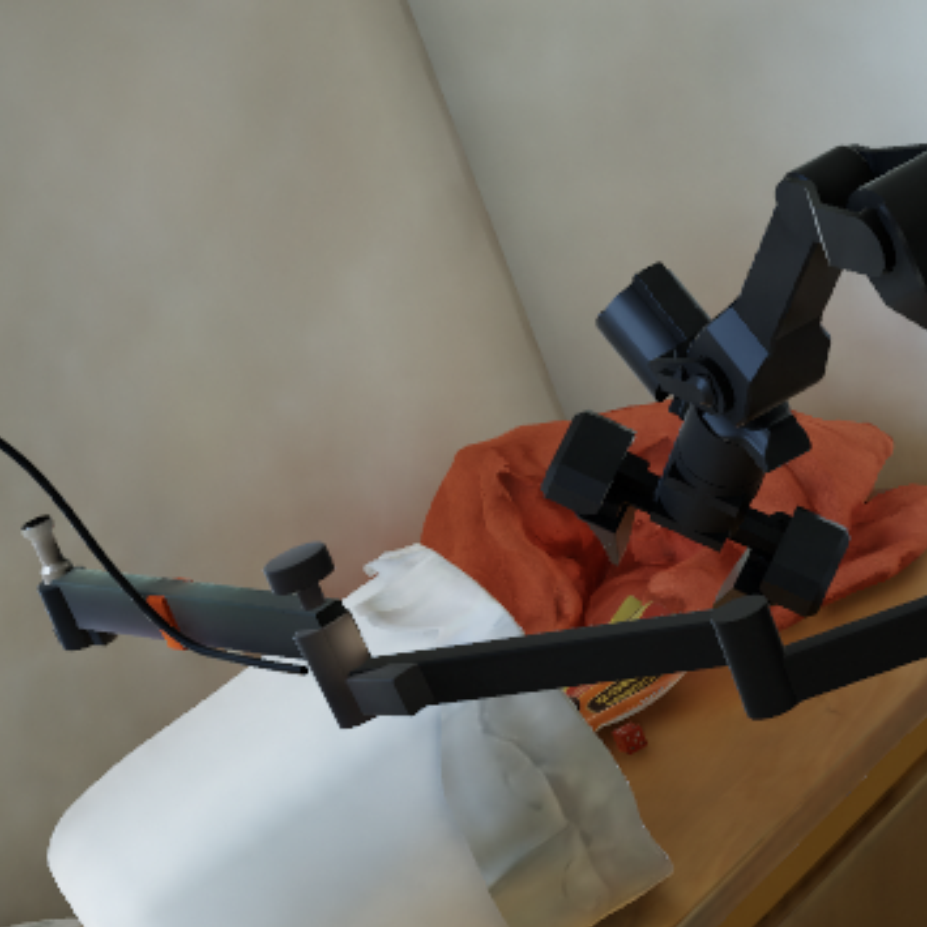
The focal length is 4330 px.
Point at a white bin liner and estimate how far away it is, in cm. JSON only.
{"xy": [575, 842], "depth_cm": 248.0}
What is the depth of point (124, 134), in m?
2.948
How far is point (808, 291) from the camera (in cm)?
242.0
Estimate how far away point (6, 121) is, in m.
2.859
